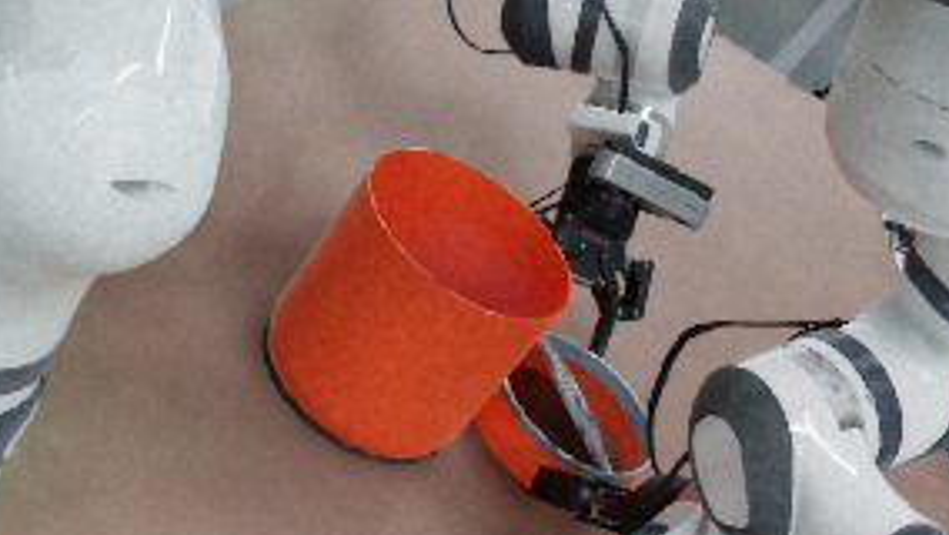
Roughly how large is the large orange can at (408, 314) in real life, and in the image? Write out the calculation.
Physical size ≈ 24.8 cm
Endpoints: (319, 434), (504, 187)
Size in the image = √((504 - 319)² + (434 - 187)²) = 309 px
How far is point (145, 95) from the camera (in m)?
0.38
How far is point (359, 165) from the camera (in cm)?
123.3
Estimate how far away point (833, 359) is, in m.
0.72
